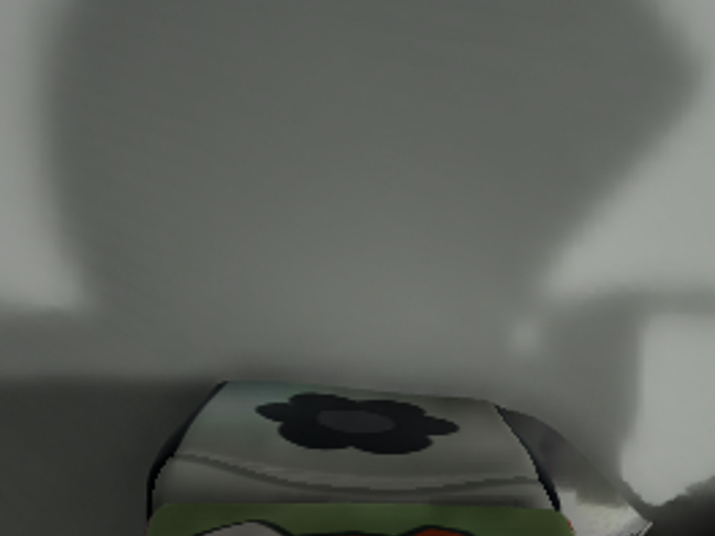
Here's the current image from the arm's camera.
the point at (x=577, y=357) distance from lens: 291 millimeters
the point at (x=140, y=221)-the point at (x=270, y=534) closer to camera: the point at (x=270, y=534)
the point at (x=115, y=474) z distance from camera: 295 millimeters
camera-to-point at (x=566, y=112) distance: 285 millimeters
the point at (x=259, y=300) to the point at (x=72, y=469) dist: 66 millimeters
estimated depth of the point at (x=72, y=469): 294 millimeters
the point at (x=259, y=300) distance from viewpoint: 290 millimeters
